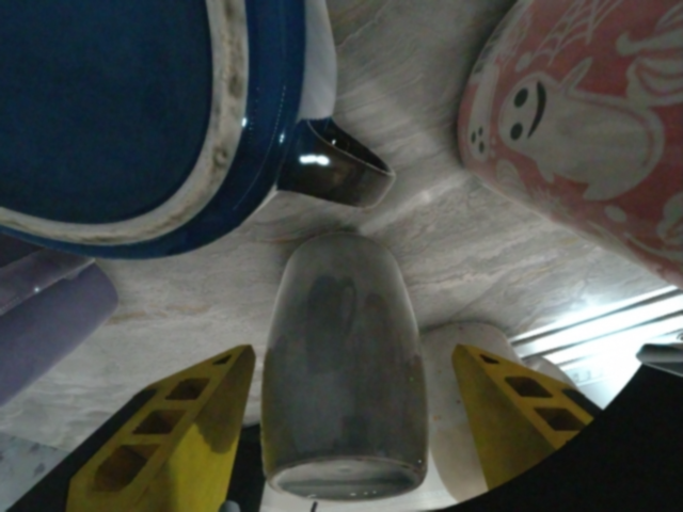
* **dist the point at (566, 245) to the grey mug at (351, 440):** 17.3 centimeters
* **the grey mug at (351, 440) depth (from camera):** 6.1 centimeters
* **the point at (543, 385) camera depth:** 7.8 centimeters
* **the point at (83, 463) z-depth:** 5.4 centimeters
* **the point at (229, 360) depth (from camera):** 9.0 centimeters
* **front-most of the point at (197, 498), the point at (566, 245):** the point at (197, 498)
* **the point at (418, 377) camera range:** 8.2 centimeters
